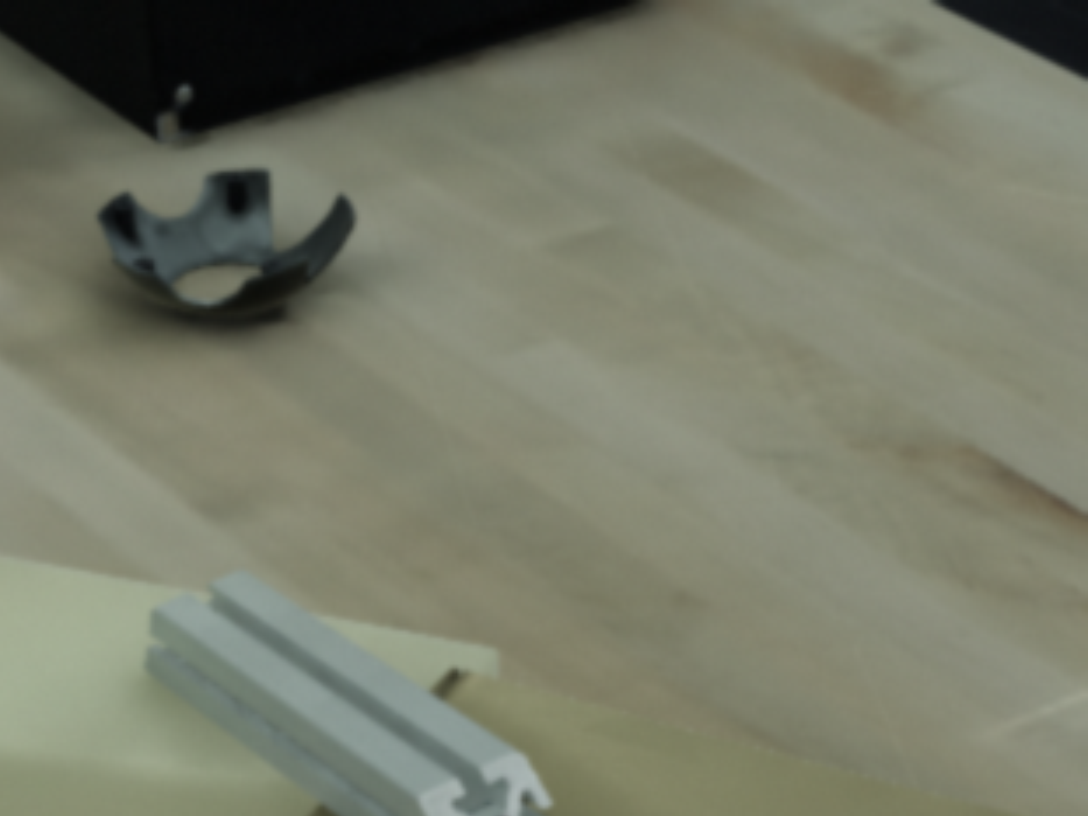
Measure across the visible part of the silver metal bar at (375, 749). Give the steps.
True size ≈ 5.3 cm
Opposite edges: (331, 808), (422, 687)
Apparent size = √((422 − 331)² + (808 − 687)²) = 151 px
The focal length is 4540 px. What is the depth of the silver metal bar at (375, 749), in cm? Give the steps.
Distance = focal length × true size ÷ apparent size = 4540 × 5.3 ÷ 151 = 159.4 cm
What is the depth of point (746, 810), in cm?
150.7
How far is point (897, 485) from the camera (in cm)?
186.8
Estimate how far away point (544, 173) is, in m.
2.13
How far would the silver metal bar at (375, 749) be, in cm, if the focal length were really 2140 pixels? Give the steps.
Distance = focal length × true size ÷ apparent size = 2140 × 5.3 ÷ 151 = 75.1 cm
